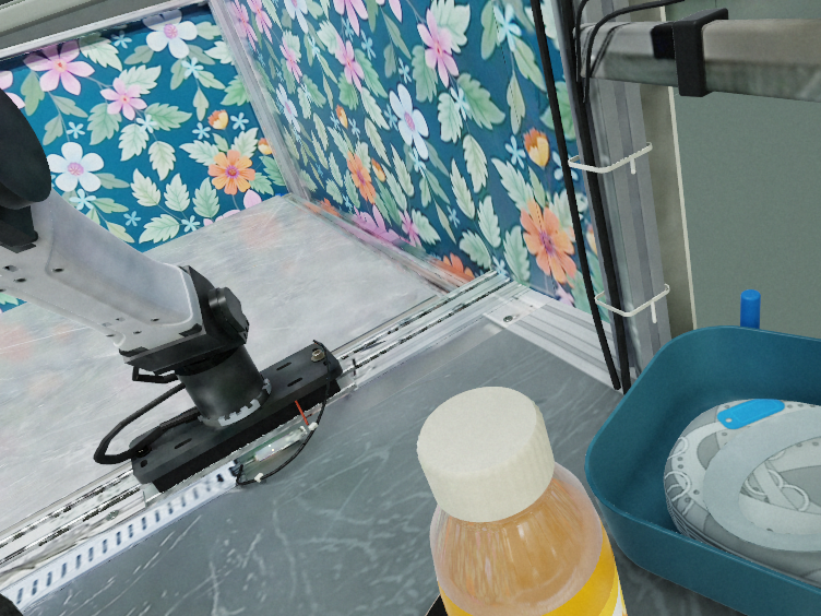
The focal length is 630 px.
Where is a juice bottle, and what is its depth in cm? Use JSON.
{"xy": [545, 523], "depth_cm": 19.2}
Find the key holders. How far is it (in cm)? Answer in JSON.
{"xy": [772, 434], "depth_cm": 37.4}
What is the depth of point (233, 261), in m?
1.019
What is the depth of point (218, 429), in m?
0.569
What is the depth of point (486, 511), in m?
0.183
